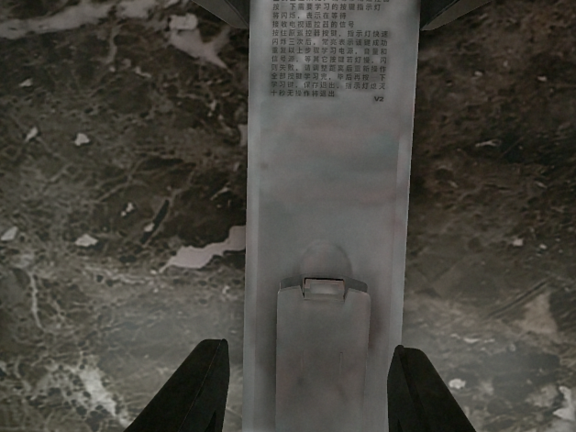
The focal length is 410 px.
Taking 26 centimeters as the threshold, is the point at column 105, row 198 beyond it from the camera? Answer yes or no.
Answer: No
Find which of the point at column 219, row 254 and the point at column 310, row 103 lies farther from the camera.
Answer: The point at column 219, row 254, I'd say.
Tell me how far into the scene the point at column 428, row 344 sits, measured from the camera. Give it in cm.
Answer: 14.0 centimeters from the camera.
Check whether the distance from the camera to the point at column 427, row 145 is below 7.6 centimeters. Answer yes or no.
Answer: No
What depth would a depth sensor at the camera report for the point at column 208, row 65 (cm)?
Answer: The point at column 208, row 65 sits about 13.2 centimeters away.
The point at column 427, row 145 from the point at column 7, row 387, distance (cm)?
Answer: Approximately 16.8 centimeters.
